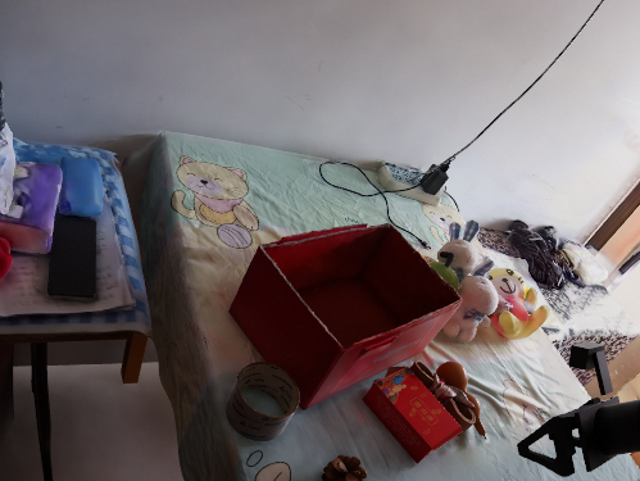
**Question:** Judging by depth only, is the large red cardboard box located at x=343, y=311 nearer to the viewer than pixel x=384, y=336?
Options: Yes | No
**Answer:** No

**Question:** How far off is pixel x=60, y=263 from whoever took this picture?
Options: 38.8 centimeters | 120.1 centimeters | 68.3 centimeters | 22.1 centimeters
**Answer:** 68.3 centimeters

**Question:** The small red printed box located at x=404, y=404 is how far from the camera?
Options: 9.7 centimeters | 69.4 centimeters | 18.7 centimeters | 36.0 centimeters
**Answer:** 69.4 centimeters

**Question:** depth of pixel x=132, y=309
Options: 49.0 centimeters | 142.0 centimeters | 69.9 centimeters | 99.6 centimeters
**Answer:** 69.9 centimeters

